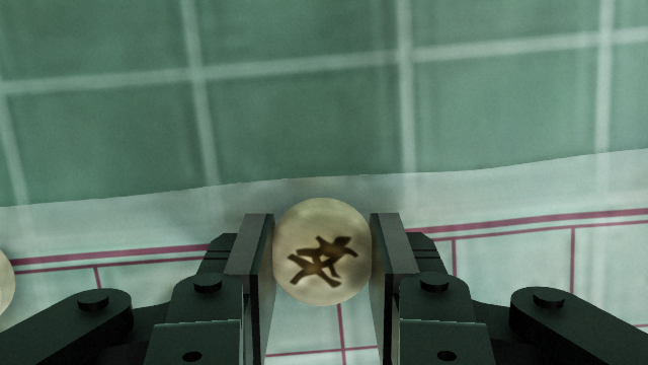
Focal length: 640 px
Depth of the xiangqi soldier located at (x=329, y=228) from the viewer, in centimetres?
14.7 cm
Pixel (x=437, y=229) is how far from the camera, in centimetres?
16.0 cm
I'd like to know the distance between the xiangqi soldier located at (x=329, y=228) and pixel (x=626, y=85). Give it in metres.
0.078 m
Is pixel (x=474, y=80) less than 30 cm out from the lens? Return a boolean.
true
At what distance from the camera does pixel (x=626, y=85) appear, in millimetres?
151 mm
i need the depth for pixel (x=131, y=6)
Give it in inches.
5.7 in
